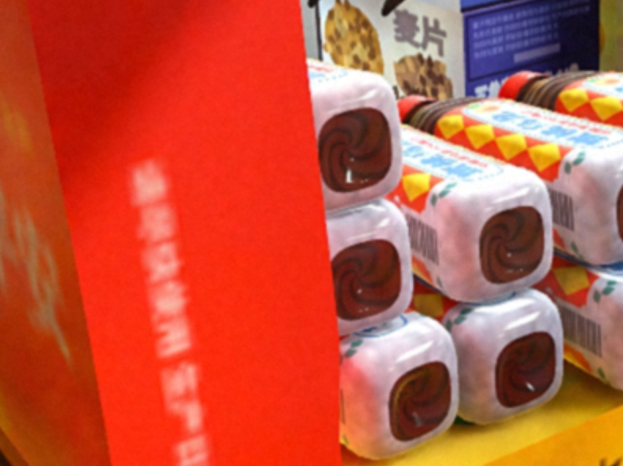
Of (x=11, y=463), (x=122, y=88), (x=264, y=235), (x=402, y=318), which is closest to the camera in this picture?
(x=122, y=88)

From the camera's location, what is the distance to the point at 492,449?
61.5 cm

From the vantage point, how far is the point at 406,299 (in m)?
0.60

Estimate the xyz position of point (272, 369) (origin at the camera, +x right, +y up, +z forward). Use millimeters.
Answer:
(-15, -51, 501)

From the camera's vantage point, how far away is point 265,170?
47.2 centimetres

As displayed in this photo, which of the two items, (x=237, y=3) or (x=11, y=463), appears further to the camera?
(x=11, y=463)

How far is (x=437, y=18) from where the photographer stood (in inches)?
83.34

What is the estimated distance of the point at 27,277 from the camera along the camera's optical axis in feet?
1.70

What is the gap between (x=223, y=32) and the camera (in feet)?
1.46

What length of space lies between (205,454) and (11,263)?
0.373 ft

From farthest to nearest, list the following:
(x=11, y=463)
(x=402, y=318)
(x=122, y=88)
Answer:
(x=402, y=318), (x=11, y=463), (x=122, y=88)

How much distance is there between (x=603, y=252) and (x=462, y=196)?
0.08 m

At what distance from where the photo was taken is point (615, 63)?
2291 millimetres

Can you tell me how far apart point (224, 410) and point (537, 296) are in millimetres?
197

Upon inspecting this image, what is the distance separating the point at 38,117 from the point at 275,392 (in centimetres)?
14.3

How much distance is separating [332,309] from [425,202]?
134mm

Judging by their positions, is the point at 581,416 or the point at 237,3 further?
the point at 581,416

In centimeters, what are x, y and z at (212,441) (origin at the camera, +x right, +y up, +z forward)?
(-3.7, -7.8, 49.7)

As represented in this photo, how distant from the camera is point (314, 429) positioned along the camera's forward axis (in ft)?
1.70

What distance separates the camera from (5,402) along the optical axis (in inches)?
23.34

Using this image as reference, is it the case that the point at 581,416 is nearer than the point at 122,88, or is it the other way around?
the point at 122,88

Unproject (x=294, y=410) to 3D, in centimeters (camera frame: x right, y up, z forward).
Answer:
(-0.7, -6.8, 51.1)

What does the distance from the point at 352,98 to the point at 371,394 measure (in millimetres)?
132
